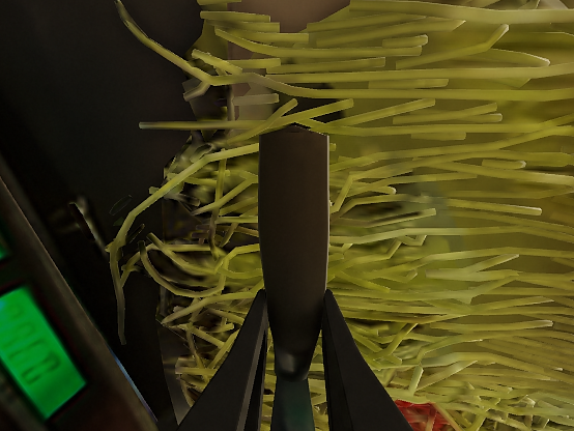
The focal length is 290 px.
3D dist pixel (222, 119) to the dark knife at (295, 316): 0.096 m
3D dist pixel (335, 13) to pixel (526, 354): 0.184 m
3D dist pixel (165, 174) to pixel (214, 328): 0.089 m
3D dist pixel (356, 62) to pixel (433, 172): 0.057 m
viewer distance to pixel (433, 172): 0.128 m
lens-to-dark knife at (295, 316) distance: 0.108 m
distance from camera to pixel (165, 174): 0.154 m
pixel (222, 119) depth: 0.141 m
